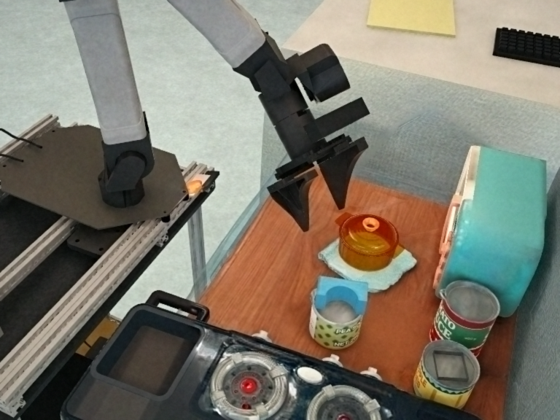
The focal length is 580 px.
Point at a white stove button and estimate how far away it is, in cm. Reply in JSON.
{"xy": [306, 375], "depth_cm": 66.8}
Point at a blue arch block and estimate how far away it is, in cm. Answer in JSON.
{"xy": [358, 295], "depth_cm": 70.5}
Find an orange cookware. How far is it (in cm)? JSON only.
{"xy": [383, 235], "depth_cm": 82.5}
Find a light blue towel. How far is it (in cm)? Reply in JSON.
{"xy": [337, 263], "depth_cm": 84.7}
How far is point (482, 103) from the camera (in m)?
1.006
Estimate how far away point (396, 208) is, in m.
0.954
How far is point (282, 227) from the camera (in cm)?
91.1
